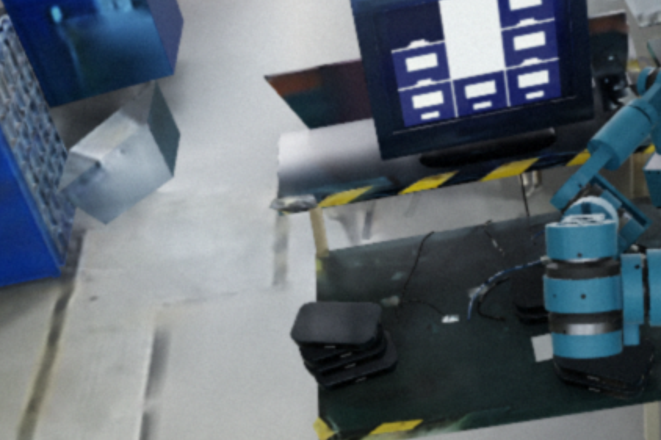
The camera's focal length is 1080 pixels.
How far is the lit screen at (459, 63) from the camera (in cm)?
217.4
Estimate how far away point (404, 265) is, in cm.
230.8
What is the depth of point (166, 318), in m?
3.56
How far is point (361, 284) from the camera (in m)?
2.29
